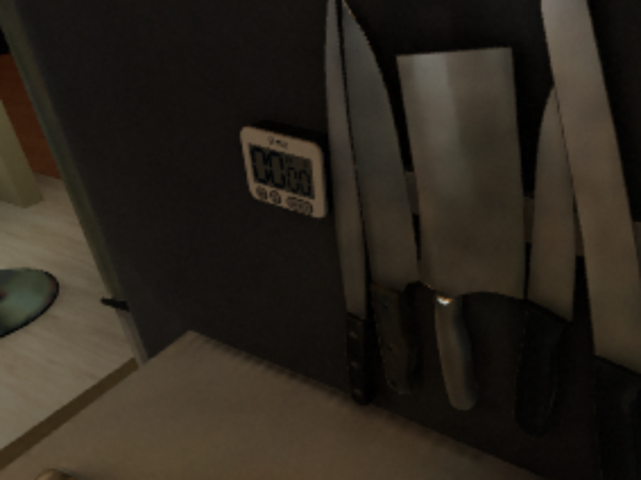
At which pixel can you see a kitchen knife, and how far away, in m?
[558, 198], 0.337 m

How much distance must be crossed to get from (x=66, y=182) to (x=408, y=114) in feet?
1.802

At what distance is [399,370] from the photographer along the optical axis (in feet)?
1.619

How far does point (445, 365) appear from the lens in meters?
0.455

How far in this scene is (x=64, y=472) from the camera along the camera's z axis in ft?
1.828

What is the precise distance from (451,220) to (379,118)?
0.280 ft

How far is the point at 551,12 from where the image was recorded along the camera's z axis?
0.294 meters

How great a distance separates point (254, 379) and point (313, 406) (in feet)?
0.269

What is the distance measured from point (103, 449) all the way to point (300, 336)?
216 millimetres

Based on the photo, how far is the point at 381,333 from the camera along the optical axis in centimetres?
48.6

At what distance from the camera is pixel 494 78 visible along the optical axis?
1.080 feet

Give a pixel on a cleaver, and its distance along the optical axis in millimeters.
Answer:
(456, 213), 388 millimeters

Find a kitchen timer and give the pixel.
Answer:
[284, 170]

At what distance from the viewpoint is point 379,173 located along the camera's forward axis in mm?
418

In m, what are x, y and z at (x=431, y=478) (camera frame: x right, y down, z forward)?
(0.101, 0.217, 0.488)

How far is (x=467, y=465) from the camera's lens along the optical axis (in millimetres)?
494

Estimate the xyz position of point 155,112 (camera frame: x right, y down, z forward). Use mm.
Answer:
(-146, -114, 571)
